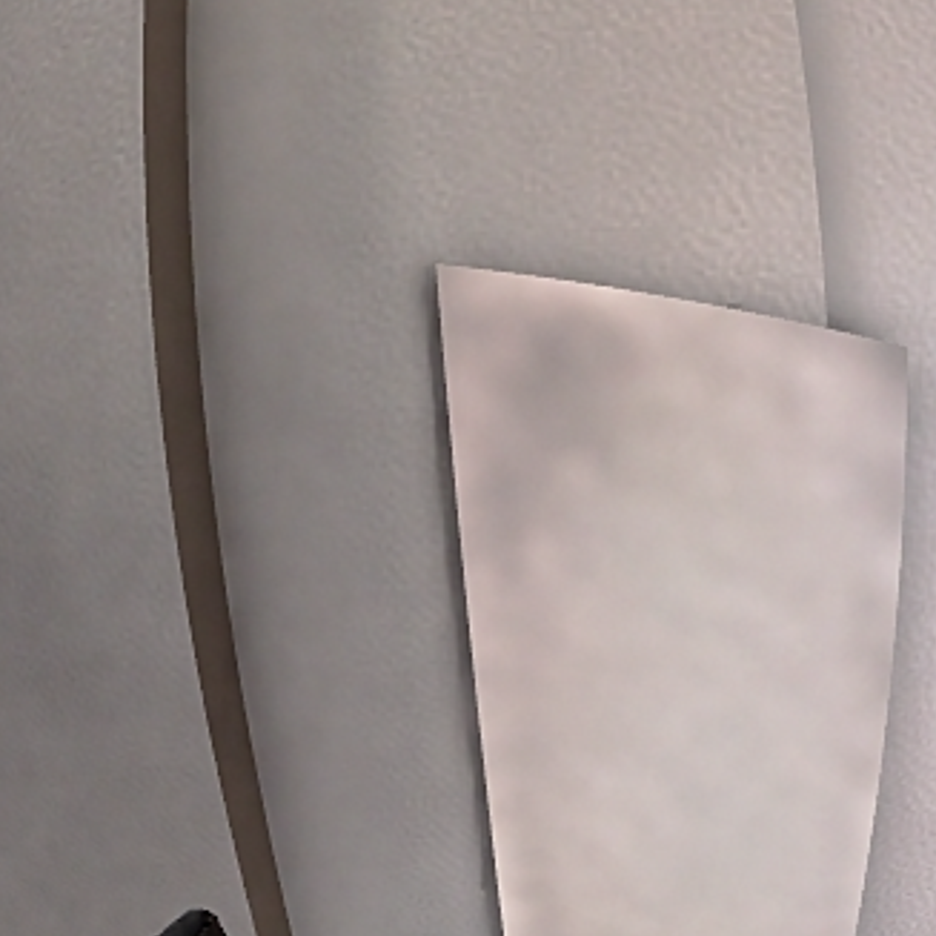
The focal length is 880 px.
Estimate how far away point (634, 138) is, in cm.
12.4
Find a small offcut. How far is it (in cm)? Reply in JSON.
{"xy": [739, 462], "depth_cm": 13.5}
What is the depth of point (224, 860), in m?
0.149
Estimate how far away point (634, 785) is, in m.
0.154
